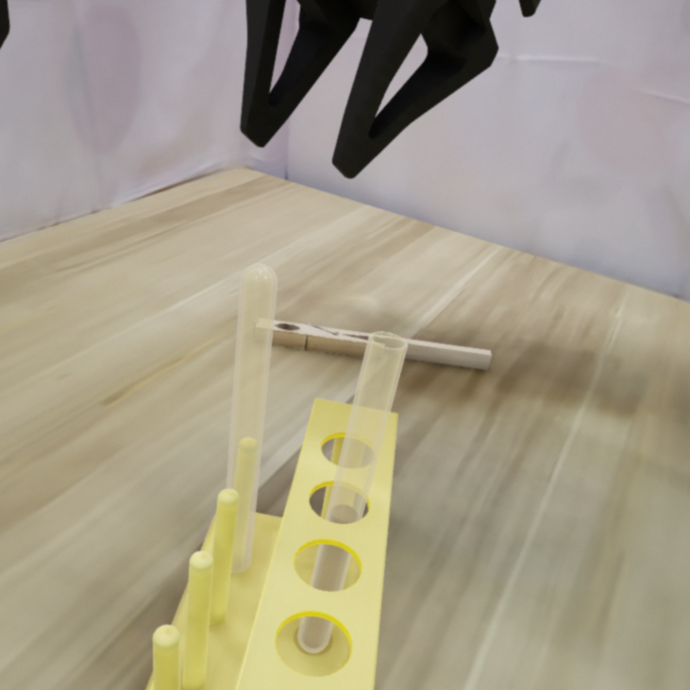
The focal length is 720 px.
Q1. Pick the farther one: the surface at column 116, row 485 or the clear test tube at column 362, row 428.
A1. The surface at column 116, row 485

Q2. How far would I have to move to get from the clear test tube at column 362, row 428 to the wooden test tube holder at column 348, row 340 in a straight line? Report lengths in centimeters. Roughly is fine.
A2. 28 centimetres

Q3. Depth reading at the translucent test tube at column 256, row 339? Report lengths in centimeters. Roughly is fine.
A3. 27 centimetres

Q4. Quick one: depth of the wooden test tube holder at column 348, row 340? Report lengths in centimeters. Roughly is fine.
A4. 53 centimetres

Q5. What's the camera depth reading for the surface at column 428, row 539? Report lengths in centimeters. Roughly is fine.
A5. 38 centimetres

